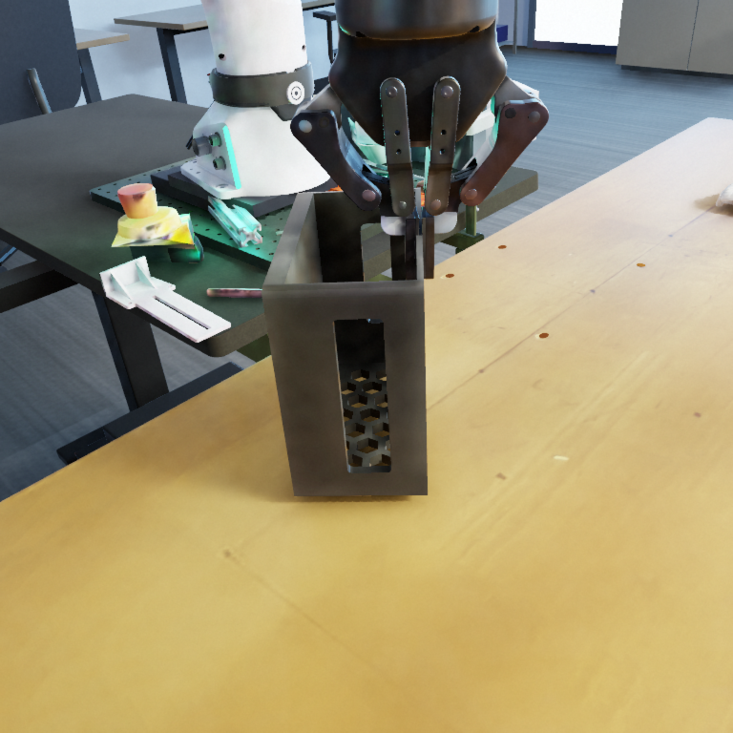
**Question:** I need the actual distance from the white bracket at pixel <117, 282> to the black basket at pixel <312, 265>, not the on-screen one.
**Answer:** 406 mm

**Question:** Of the black basket at pixel <312, 265> and the emergency stop button at pixel <169, 240>, which is a longer way from the camera?
**Answer:** the emergency stop button

**Question:** The spot at pixel <79, 195> — depth?
**Answer:** 1080 mm

**Question:** How far does the white bracket at pixel <117, 282> lie from the point of view of this shot?
**Answer:** 759 mm

**Question:** Need the closer of the spot at pixel <685, 388> and the spot at pixel <311, 543> to the camera.
**Answer:** the spot at pixel <311, 543>

**Question:** Which sits further from the lens, the spot at pixel <586, 506> or the spot at pixel <726, 602>?
**Answer:** the spot at pixel <586, 506>

